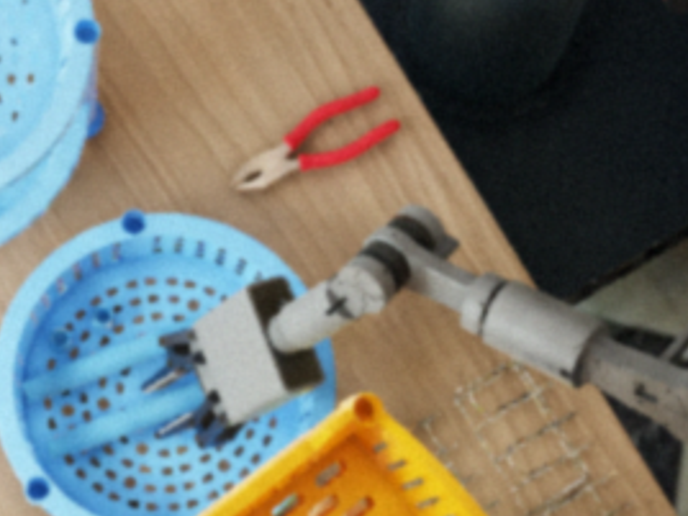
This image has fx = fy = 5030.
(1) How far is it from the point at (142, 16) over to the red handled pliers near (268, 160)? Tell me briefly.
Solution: 0.17 m
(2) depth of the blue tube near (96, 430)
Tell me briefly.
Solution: 4.29 m from the camera.
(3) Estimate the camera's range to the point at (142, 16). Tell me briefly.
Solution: Approximately 4.39 m.
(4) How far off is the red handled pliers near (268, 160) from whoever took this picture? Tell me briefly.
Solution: It's about 4.36 m away.
